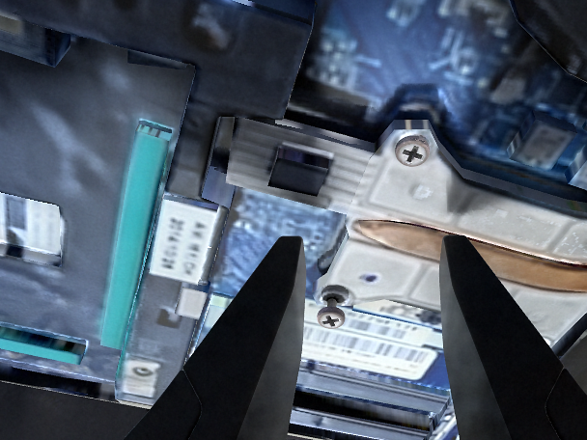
Prompt: Question for the scene: gripper goes 20 mm ahead in its facing direction — is the screw seen at 406,155 still beyond it? Return a boolean.
Response: False

Prompt: My fingers vs the screw seen at 406,155: how far apart, left to right? Use millimetres.
Response: About 6 mm right, I think.

Prompt: How far forward, along the gripper's axis, is the point at 138,36 from the tips of the jaws? Use millimetres.
Response: I'd say 8 mm.

Prompt: Is the point at 326,403 right of the gripper or left of it?
Response: From what I can see, left.

Prompt: How far apart sideways are the gripper tips and the point at 138,36, and in what direction? Use millimetres.
Response: 36 mm left, approximately.

